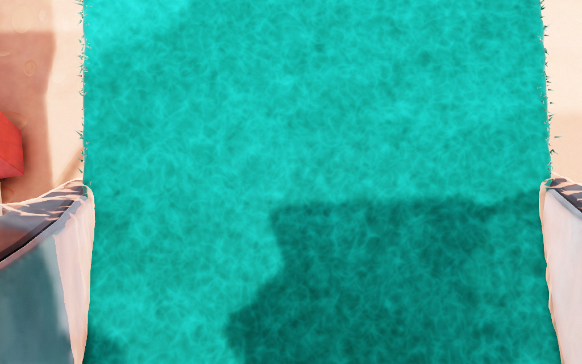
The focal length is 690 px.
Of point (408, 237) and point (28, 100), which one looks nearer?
point (408, 237)

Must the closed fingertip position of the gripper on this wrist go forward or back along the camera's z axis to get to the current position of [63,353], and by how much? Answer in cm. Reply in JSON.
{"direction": "back", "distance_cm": 1.9}

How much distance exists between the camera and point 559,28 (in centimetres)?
21.5

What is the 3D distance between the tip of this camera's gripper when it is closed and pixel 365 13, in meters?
0.03

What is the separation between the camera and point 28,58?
0.692 ft

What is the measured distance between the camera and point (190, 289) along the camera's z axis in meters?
0.09

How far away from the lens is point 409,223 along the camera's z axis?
3.66 inches

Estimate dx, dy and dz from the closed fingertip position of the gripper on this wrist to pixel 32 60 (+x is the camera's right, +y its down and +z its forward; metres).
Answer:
(-0.083, -0.046, 0.111)

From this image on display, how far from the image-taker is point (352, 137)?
0.316 feet

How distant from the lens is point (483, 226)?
9.2 cm

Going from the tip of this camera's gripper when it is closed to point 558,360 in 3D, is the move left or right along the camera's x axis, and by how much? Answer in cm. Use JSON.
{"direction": "right", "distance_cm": 3.0}

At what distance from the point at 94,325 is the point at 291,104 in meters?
0.04

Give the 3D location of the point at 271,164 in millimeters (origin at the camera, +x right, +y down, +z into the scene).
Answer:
(-3, -2, 95)

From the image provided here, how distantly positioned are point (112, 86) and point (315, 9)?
0.03 metres

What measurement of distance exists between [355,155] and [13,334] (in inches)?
1.94

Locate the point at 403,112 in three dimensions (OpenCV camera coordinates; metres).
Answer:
(0.016, -0.010, 0.097)

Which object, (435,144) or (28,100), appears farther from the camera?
(28,100)

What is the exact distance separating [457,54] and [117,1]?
0.163 ft

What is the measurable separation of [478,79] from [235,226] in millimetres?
40

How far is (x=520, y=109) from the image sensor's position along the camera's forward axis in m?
0.10

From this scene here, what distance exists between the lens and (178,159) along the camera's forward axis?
0.09 metres

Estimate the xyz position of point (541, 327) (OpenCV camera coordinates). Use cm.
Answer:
(3.2, 1.9, 8.7)

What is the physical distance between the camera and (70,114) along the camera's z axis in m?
0.21

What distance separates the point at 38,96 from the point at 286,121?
0.444 feet

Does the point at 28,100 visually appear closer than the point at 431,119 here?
No
